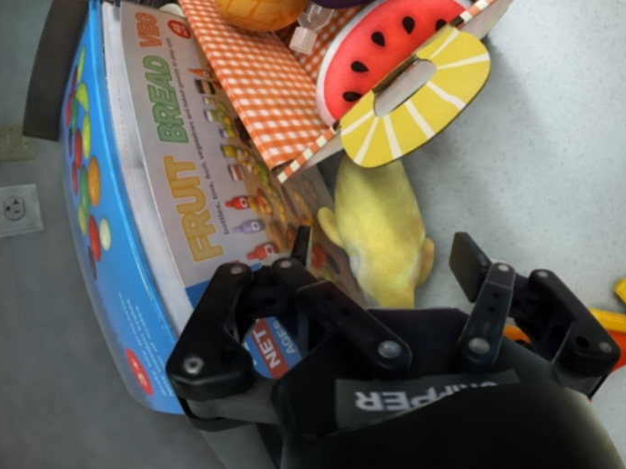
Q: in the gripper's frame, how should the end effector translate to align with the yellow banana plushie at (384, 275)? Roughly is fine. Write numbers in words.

right by one centimetre, then down by three centimetres

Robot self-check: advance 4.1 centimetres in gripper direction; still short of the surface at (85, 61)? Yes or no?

no

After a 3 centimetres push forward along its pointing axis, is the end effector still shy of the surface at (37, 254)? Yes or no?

yes

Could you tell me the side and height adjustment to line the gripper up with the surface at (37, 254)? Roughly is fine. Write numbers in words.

left by thirty-eight centimetres, then down by seven centimetres

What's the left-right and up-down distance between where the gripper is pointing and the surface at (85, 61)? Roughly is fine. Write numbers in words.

left by twenty centimetres, then up by twelve centimetres

